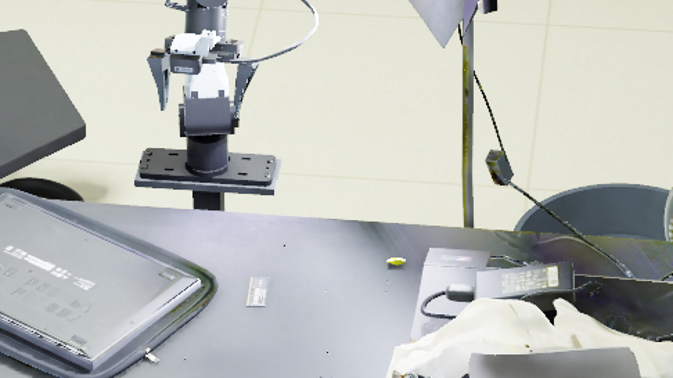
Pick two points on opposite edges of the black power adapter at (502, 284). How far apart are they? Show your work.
True size ≈ 17.0 cm
Edge pixels: (446, 291), (574, 277)
Size in the image = sqrt((574 - 446)^2 + (291 - 277)^2) = 129 px
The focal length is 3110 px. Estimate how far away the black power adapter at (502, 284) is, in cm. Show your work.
Distance from the camera = focal length * true size / size in the image = 3110 * 17.0 / 129 = 409.8 cm
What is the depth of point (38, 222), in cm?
450.9
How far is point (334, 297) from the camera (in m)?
4.393
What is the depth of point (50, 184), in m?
5.703
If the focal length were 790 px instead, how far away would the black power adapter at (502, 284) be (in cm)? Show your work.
Distance from the camera = focal length * true size / size in the image = 790 * 17.0 / 129 = 104.1 cm
